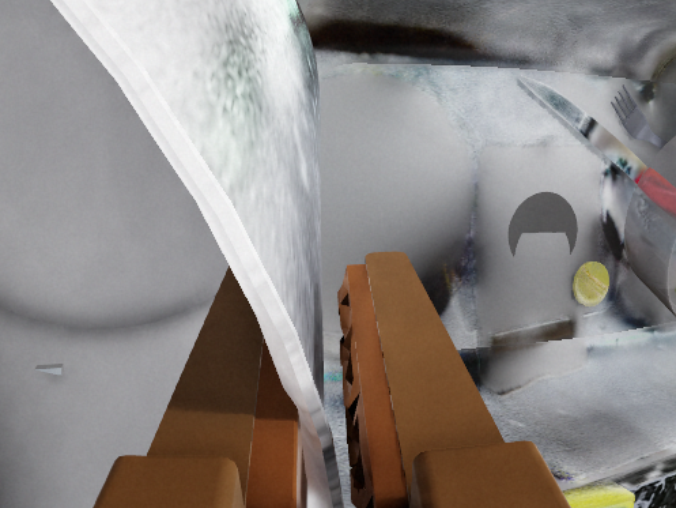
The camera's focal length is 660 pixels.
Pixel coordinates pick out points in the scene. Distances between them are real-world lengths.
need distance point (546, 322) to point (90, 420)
About 0.49 m, straight-line.
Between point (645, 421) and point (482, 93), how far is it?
Straight line: 0.31 m.
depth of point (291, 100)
Maybe 0.08 m.
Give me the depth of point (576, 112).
I'd estimate 0.54 m.
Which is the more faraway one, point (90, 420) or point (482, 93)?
That would be point (482, 93).
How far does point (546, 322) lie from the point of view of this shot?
Looks like 0.58 m.
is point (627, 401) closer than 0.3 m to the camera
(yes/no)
no
